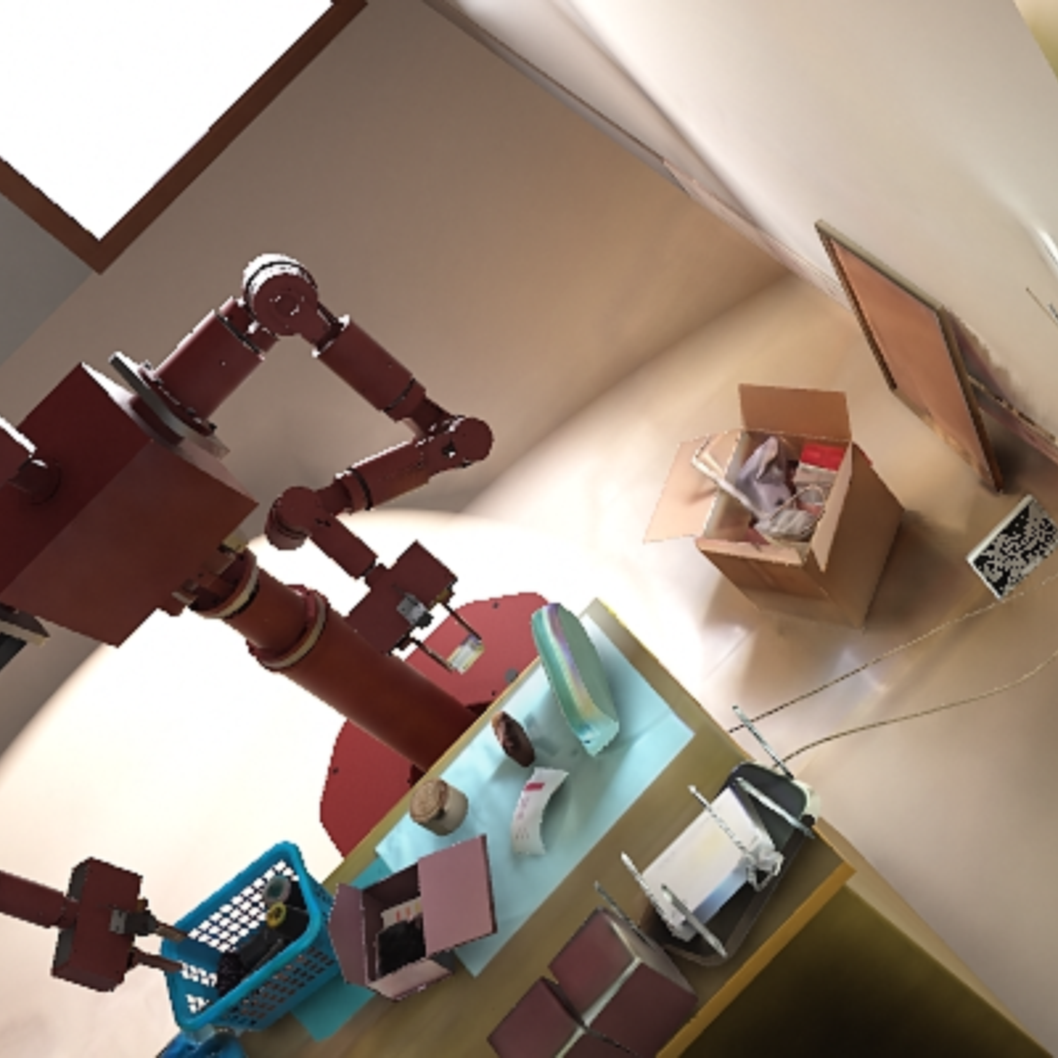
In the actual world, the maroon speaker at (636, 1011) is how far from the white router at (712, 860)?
It comes to 0.20 meters.
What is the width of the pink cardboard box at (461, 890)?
roughly 0.22 meters
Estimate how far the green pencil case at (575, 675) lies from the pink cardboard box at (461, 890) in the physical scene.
They're about 0.31 meters apart.
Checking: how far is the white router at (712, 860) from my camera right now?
About 2.37 meters.
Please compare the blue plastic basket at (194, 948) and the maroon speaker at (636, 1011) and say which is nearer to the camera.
The maroon speaker is closer.
